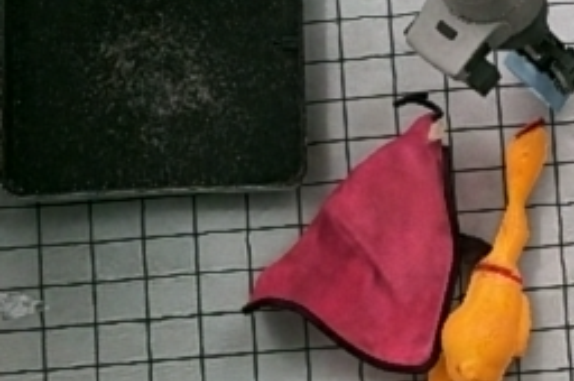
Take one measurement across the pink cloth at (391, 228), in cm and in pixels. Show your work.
Physical size ≈ 22.1 cm
Edges: (336, 342), (443, 123)
Apparent size = sqrt((443 - 336)^2 + (342 - 123)^2) = 244 px
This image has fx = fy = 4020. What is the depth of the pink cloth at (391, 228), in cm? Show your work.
Distance from the camera = focal length * physical size / apparent size = 4020 * 22.1 / 244 = 364.1 cm
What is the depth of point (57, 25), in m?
3.731
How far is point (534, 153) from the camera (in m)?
3.677
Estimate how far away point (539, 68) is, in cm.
361.3
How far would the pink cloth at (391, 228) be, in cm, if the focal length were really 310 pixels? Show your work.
Distance from the camera = focal length * physical size / apparent size = 310 * 22.1 / 244 = 28.1 cm
